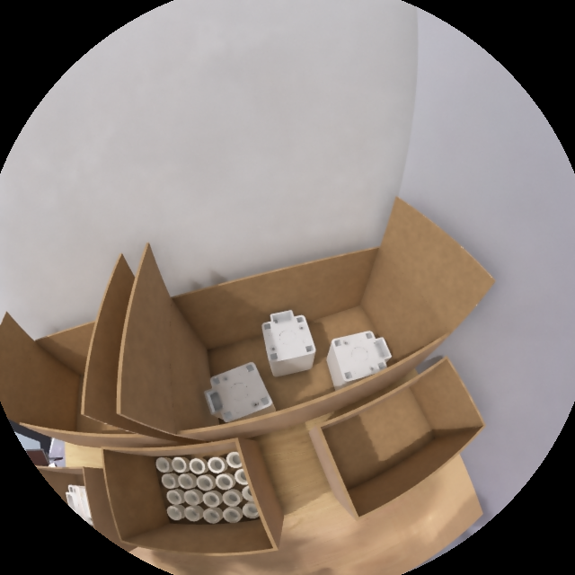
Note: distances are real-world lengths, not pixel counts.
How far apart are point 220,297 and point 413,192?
26.3 centimetres

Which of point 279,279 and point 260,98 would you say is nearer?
point 260,98

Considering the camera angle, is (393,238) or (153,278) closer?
(153,278)

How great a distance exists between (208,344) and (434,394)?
321mm

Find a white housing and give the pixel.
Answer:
(280, 344)

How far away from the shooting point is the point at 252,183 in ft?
0.581

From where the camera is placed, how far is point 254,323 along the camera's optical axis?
0.295m

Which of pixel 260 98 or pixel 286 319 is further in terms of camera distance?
pixel 286 319

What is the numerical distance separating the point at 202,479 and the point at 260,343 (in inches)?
8.48

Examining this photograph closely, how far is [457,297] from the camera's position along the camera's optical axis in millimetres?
157

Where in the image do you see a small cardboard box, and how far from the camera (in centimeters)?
(381, 468), 17.9 centimeters

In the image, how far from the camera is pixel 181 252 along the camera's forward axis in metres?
0.202

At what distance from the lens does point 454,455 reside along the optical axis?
108 mm

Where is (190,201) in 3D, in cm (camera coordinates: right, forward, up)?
(-8.8, 16.9, 7.8)

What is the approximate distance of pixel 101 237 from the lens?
15.2 centimetres

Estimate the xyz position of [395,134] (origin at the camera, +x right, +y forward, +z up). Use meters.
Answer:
(0.119, 0.170, 0.168)

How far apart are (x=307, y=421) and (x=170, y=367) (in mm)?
181

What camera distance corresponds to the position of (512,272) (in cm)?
11.1

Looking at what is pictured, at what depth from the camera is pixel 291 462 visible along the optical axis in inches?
7.83
